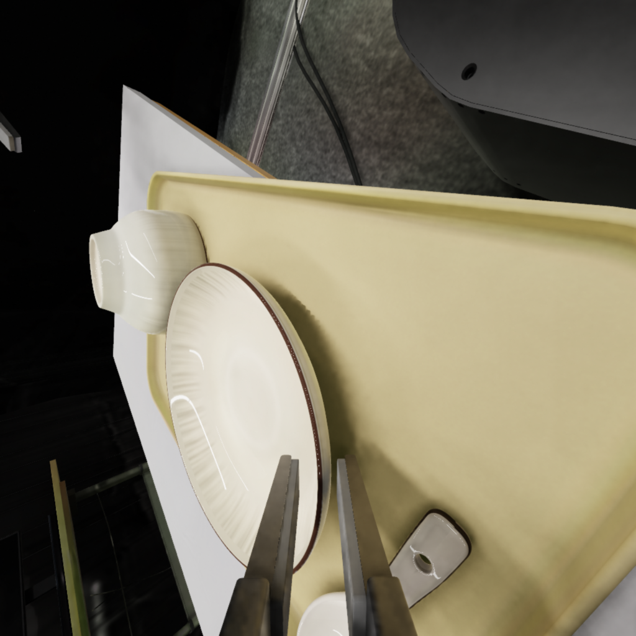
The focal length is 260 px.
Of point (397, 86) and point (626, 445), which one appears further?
point (397, 86)

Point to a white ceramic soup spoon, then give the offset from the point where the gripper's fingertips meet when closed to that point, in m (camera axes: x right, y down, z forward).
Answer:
(453, 545), offset (0.049, 0.017, -0.012)

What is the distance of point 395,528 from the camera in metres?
0.118

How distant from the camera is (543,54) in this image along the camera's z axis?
208 mm

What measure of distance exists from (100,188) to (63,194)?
125 millimetres

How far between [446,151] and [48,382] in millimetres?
1801

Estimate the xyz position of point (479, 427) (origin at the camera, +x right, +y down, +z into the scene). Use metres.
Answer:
(0.056, 0.038, 0.091)

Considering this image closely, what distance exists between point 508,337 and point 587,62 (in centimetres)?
26.0

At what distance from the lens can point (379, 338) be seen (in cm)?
11.5

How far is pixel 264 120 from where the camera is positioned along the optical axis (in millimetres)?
1052

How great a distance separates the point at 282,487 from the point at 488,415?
0.074 metres

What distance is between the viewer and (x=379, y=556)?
0.067m

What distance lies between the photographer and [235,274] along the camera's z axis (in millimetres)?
130

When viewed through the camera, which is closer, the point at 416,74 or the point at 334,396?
the point at 334,396

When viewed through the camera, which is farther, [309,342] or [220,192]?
[220,192]

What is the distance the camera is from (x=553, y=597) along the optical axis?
7.7 cm

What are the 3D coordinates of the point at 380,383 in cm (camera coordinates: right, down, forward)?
(2.8, 2.9, 11.7)

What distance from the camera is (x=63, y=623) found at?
89.2 cm
